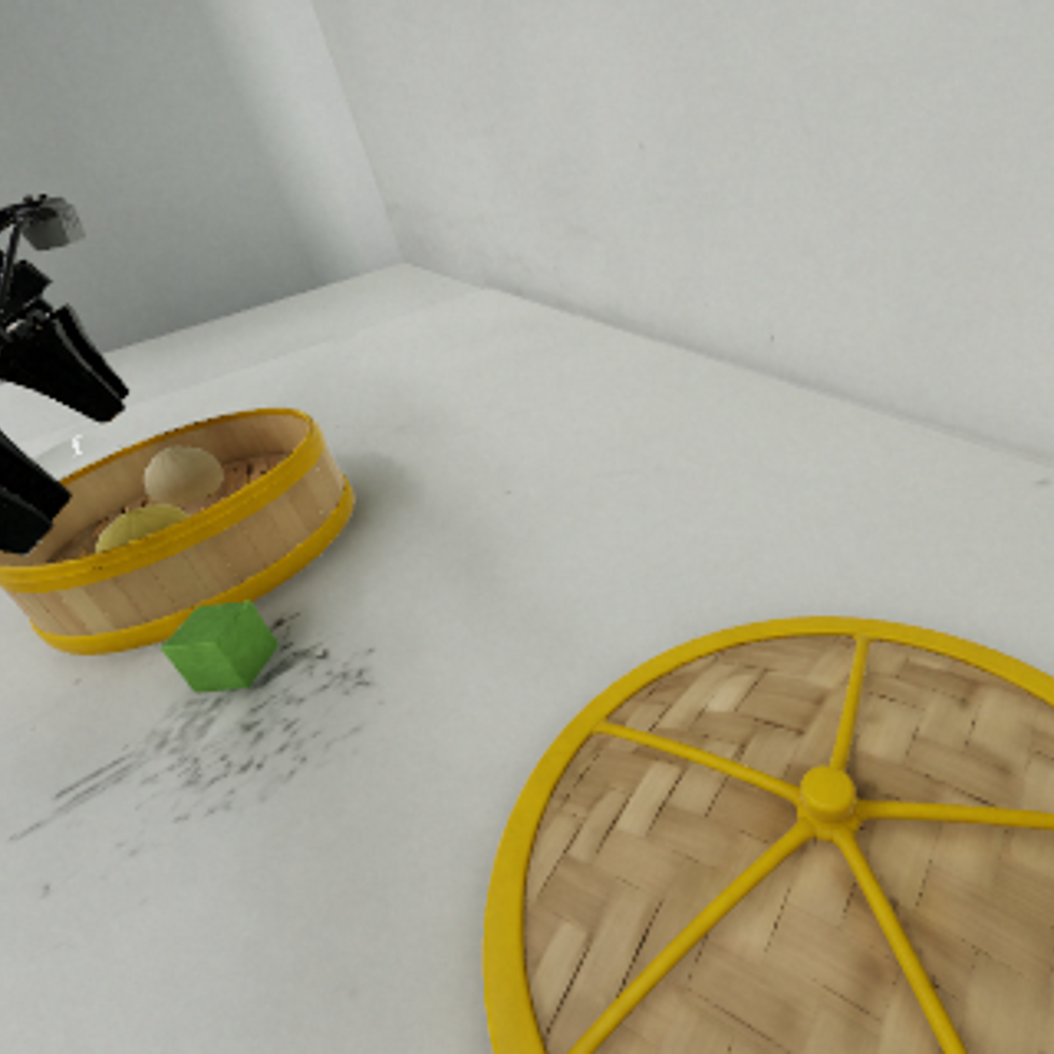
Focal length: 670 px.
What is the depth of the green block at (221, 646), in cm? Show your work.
Actual span ≈ 5.1 cm
Edge pixels: (194, 611), (251, 684)
Span in the image = √((251 - 194)² + (684 - 611)²) = 93 px
Depth = focal length × actual span / span in the image = 670 × 5.1 / 93 = 36.7 cm
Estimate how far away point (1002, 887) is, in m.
0.172
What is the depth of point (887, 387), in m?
0.452
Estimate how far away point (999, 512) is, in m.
0.349
